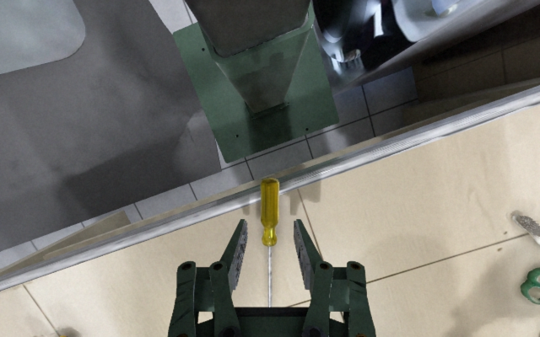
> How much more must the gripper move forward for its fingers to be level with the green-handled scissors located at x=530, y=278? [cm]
about 3.2 centimetres
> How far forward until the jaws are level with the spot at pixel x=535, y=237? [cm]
about 3.1 centimetres
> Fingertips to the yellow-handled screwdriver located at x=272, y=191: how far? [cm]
about 4.1 centimetres
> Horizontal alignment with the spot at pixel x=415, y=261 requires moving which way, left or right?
right
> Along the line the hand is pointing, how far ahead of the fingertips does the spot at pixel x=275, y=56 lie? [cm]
about 12.6 centimetres
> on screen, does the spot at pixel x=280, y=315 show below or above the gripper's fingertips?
below
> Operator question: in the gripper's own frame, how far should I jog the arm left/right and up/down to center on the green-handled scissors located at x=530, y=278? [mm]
right by 348 millimetres, down by 89 millimetres
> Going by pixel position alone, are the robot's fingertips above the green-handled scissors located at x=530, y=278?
yes
